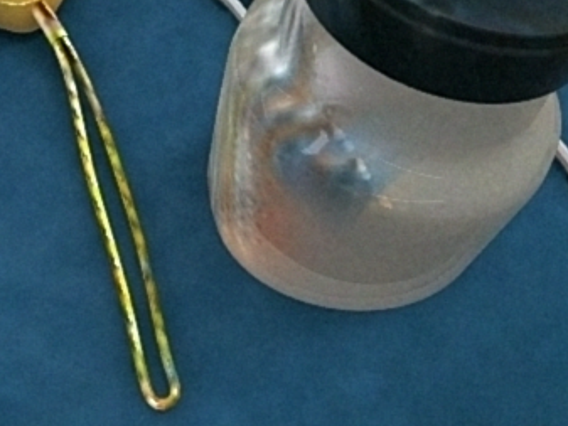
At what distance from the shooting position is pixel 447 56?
12.0 cm

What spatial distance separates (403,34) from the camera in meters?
0.12

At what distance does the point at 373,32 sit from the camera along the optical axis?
12.3cm

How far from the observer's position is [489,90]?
126 mm

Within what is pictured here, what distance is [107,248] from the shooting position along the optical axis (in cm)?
18.2

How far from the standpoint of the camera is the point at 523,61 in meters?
0.12
